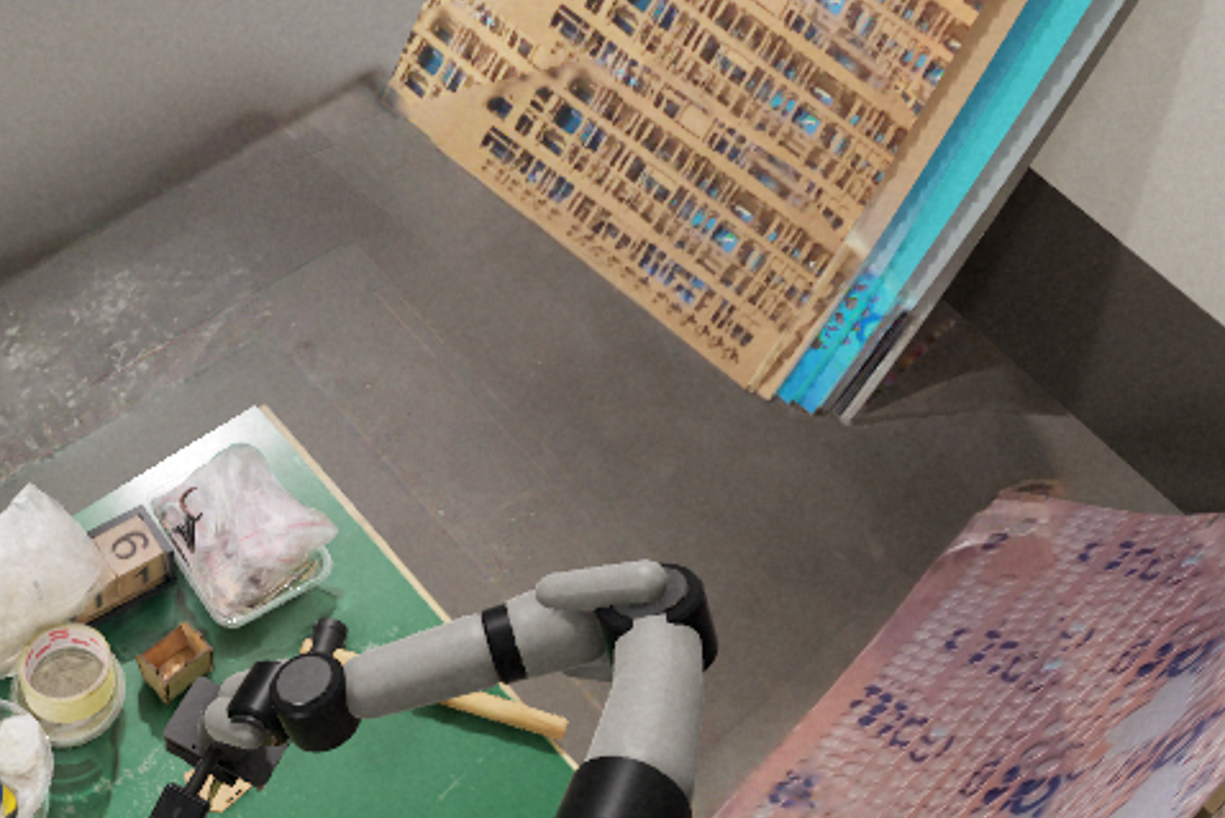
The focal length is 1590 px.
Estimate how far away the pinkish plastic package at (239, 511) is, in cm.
174.1
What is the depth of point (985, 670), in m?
2.513
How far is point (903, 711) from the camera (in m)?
2.526
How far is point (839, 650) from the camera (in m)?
2.718
